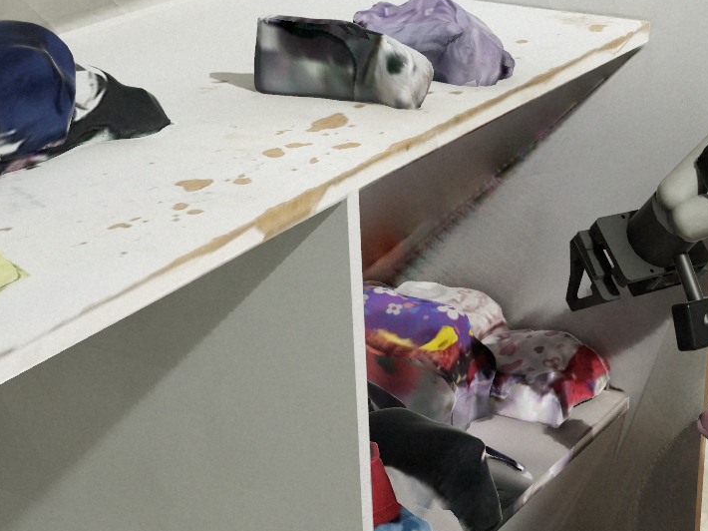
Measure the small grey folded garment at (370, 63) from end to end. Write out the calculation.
True size ≈ 14.7 cm
Edges: (254, 51), (433, 71)
Size in the image = √((433 - 254)² + (71 - 51)²) = 180 px
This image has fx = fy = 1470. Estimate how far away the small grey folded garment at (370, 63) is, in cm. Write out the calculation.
Depth = focal length × true size / size in the image = 1470 × 14.7 / 180 = 120.0 cm
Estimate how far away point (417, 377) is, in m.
1.475
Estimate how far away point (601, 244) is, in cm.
131.0
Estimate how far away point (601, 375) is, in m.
1.562
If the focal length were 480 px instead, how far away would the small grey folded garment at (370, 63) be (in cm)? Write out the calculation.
Depth = focal length × true size / size in the image = 480 × 14.7 / 180 = 39.2 cm
